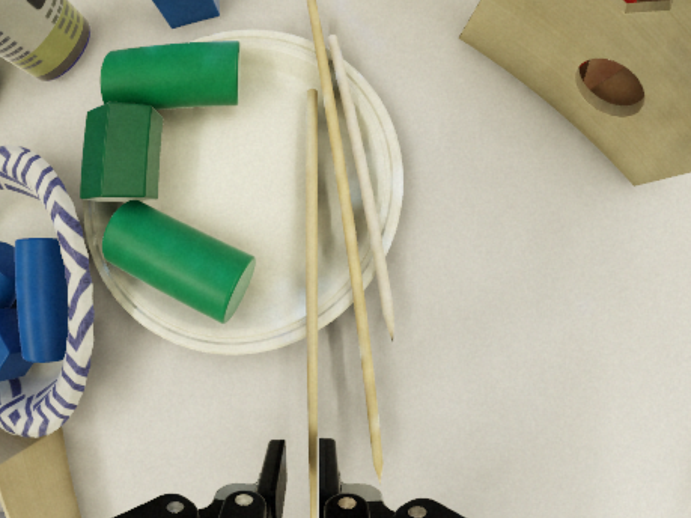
[request] depth of the skewer at [313, 164]
Give it in m. Number only.
[reply] 0.139
[request] depth of the blue spray bottle at [18, 15]
Give it in m. Number only.
[reply] 0.088
[request] depth of pixel [148, 449]
Give it in m. Number only.
[reply] 0.149
[request] depth of the green block at [107, 178]
Give it in m. Number only.
[reply] 0.111
[request] depth of pixel [339, 283]
Give it in m. Number only.
[reply] 0.140
[request] depth of pixel [188, 116]
Give it in m. Number only.
[reply] 0.146
